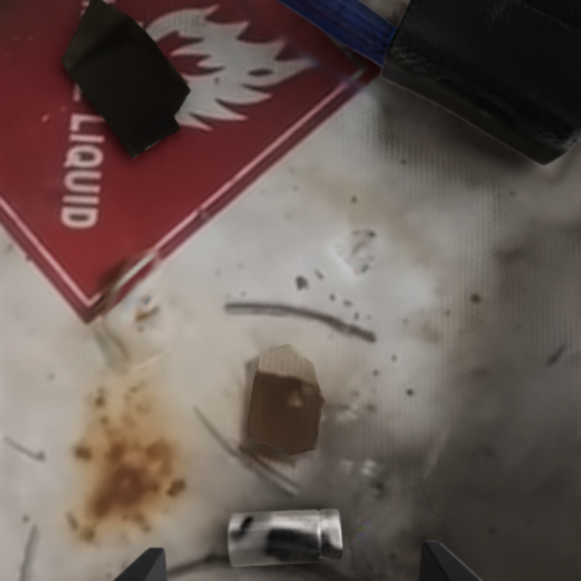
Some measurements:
(1) Is the gap between the camera and the dark flat scrap at pixel <103, 75> smaller than 20 centimetres? Answer yes or no.
Solution: Yes.
(2) Distance of the brown flat scrap at pixel <289, 382> relative to the spot at <142, 42>? Roughly is fine. Don't use digits.
Solution: Nine centimetres.
(3) How far is the steel spacer at pixel <265, 547> from me, looking through this camera? Roughly is fine. Don't use digits.
Solution: Twelve centimetres.
(4) the brown flat scrap at pixel <289, 382> further than 6 centimetres from cam
Answer yes or no.
Solution: Yes.
(5) Is the spot at <142, 42> or the spot at <564, 118> the nearer one?
Solution: The spot at <564, 118>.
(6) Am I right that the spot at <358, 42> is closer to the camera than the spot at <438, 554>, or not? Answer yes or no.
Solution: No.
(7) Quick one: depth of the spot at <248, 542>? Roughly is fine. Don't use digits.
Solution: Twelve centimetres.
